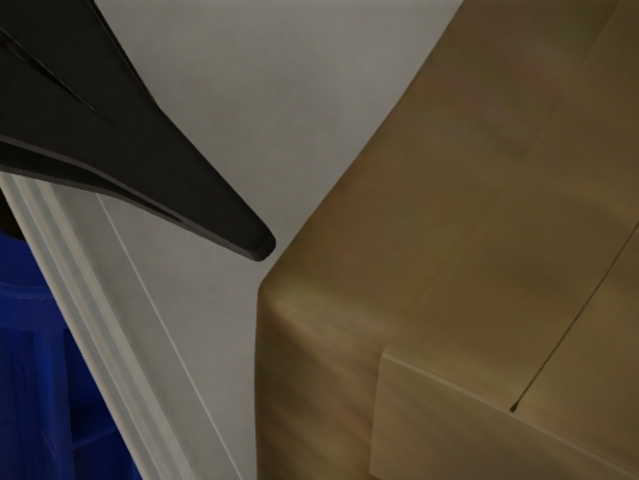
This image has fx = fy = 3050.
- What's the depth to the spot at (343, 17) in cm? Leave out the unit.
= 64
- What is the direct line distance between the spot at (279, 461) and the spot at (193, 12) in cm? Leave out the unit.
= 15
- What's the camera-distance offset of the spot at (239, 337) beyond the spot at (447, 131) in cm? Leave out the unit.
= 10
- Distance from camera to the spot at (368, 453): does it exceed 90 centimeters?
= no
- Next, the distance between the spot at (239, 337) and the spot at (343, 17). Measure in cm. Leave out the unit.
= 8
